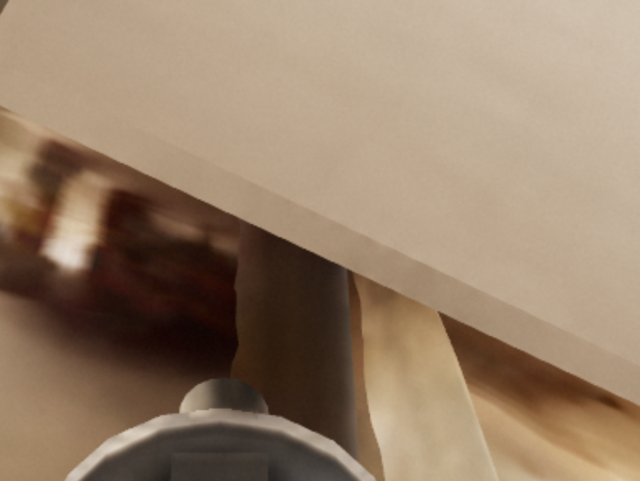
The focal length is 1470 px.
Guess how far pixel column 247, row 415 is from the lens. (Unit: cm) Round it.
13 centimetres
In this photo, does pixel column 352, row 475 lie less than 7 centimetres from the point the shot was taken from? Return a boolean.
false
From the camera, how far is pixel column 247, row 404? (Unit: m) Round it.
0.15 metres
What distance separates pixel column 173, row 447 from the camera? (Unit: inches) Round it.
5 inches
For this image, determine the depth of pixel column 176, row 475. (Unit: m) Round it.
0.12 metres
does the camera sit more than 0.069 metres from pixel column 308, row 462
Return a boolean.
true
